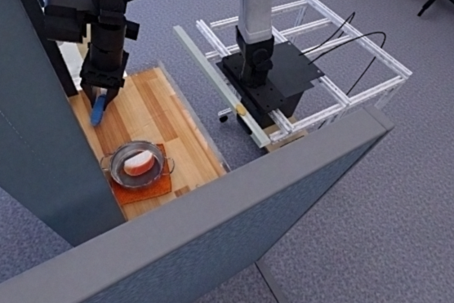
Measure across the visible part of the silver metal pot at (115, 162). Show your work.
Physical size ~ 9.8 cm
Edges: (114, 179), (160, 148)
Size in pixels = sqrt((160 - 114)**2 + (179 - 148)**2) = 55 px
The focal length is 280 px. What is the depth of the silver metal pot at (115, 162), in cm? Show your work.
Depth = focal length * physical size / size in pixels = 280 * 9.8 / 55 = 49.9 cm
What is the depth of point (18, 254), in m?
0.969
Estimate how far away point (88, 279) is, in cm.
23.3
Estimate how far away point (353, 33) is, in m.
0.918
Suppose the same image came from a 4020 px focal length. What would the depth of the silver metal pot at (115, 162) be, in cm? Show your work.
Depth = focal length * physical size / size in pixels = 4020 * 9.8 / 55 = 716.3 cm
